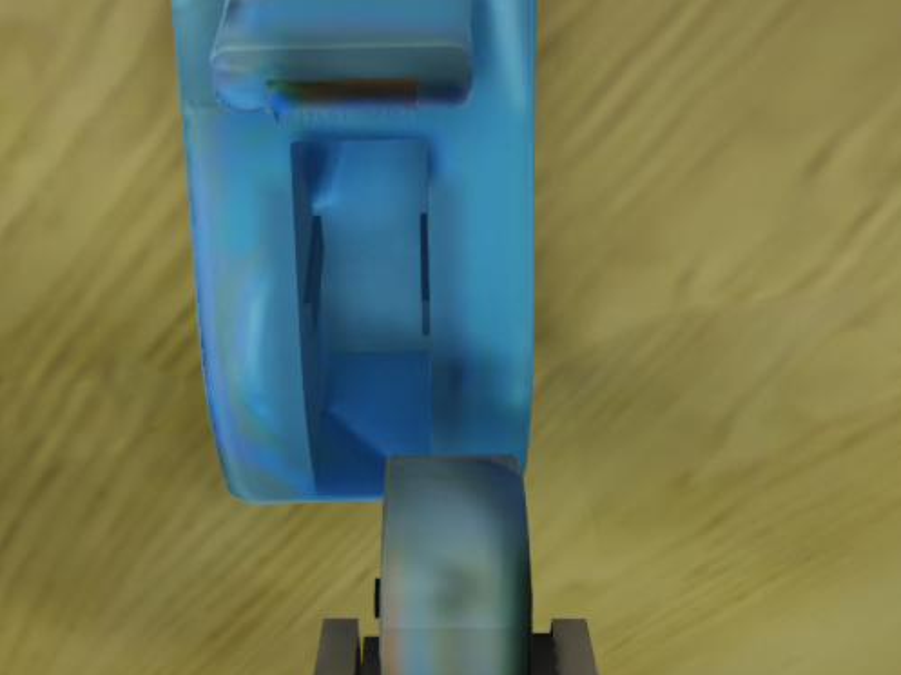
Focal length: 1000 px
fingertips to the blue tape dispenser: 75 mm.
